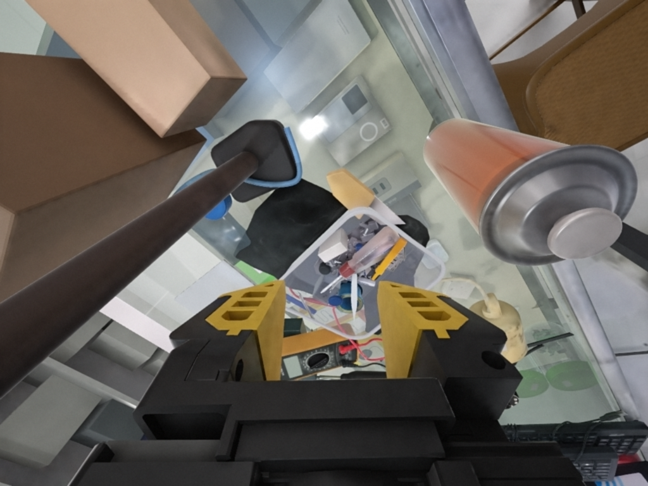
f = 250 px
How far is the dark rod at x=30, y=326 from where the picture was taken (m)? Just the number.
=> 0.081
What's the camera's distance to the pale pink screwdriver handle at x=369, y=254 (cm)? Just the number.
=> 28.8
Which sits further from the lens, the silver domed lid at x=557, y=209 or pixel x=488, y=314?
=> pixel x=488, y=314
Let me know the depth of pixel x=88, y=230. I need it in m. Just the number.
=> 0.202
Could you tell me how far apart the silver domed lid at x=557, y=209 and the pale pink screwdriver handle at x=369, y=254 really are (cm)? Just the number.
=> 18.5
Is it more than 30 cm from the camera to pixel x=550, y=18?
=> yes
